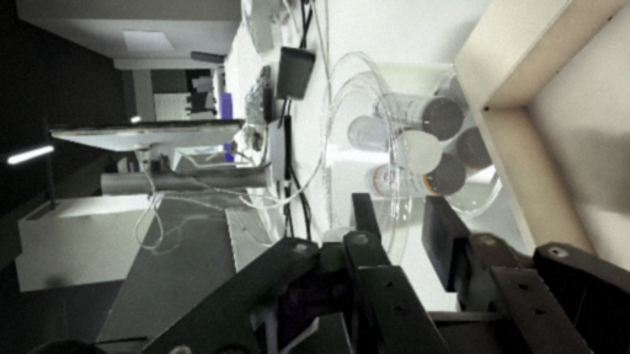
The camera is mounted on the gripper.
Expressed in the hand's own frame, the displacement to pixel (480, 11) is 0.06 metres right, 0.08 metres up and 0.10 metres forward.
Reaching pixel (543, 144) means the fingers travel 0.08 metres right, 0.02 metres up and 0.04 metres forward.
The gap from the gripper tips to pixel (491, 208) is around 0.10 metres.
